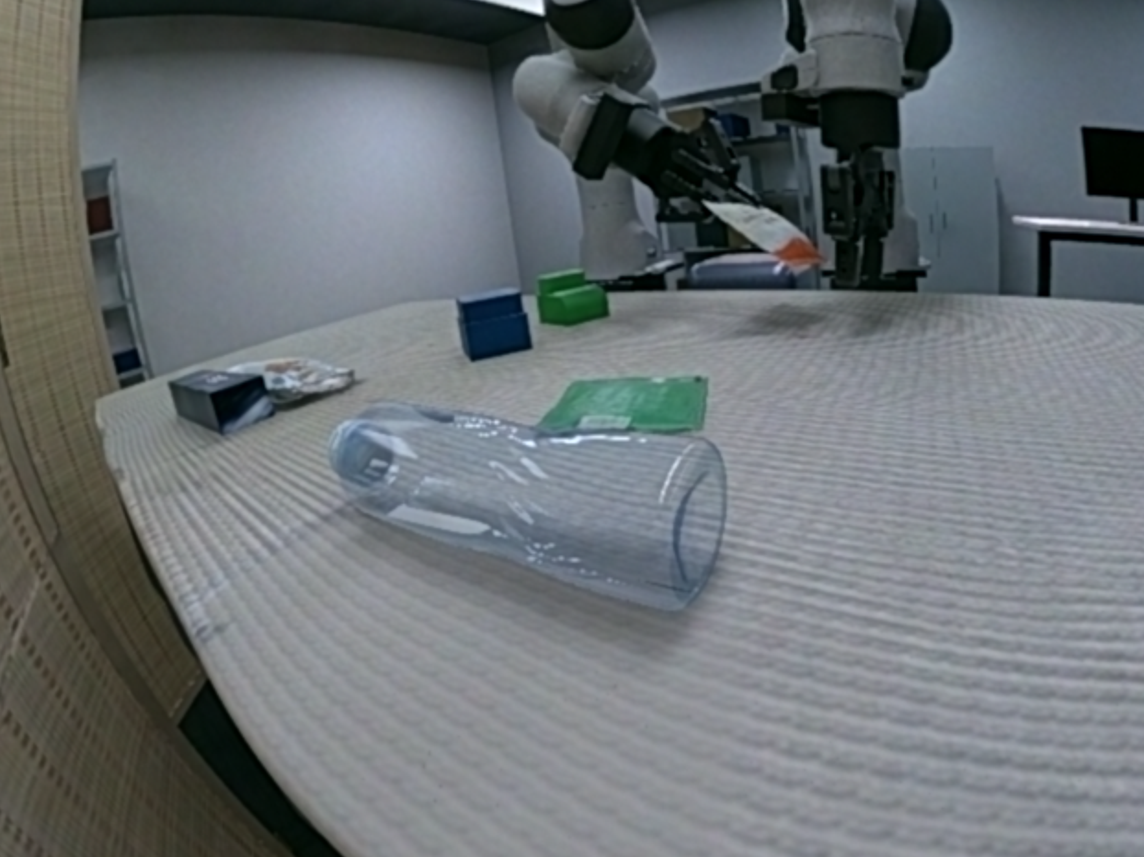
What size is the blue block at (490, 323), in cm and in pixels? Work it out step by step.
Physical span ≈ 6.7 cm
Edge pixels: (459, 330), (527, 317)
Span in the image = sqrt((527 - 459)^2 + (330 - 317)^2) = 69 px
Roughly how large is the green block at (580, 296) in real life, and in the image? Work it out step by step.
Physical span ≈ 8.4 cm
Edge pixels: (537, 303), (604, 293)
Span in the image = sqrt((604 - 537)^2 + (303 - 293)^2) = 68 px
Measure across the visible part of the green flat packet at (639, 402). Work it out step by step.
Physical span ≈ 9.6 cm
Edge pixels: (557, 402), (706, 402)
Span in the image = 706 - 557 = 149 px
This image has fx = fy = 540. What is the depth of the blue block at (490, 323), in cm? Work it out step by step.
Distance from the camera = focal length * physical span / span in the image = 540 * 6.7 / 69 = 52.4 cm
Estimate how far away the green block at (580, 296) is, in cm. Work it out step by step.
Distance from the camera = focal length * physical span / span in the image = 540 * 8.4 / 68 = 66.7 cm
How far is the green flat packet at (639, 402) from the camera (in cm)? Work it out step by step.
Distance from the camera = focal length * physical span / span in the image = 540 * 9.6 / 149 = 34.8 cm
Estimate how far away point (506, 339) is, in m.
0.525
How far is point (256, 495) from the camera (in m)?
0.273
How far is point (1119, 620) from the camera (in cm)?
9.0
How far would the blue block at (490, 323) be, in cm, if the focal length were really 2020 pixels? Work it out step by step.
Distance from the camera = focal length * physical span / span in the image = 2020 * 6.7 / 69 = 196.1 cm
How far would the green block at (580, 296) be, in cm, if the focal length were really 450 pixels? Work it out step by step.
Distance from the camera = focal length * physical span / span in the image = 450 * 8.4 / 68 = 55.6 cm
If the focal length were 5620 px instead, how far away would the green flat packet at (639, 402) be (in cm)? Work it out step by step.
Distance from the camera = focal length * physical span / span in the image = 5620 * 9.6 / 149 = 362.1 cm
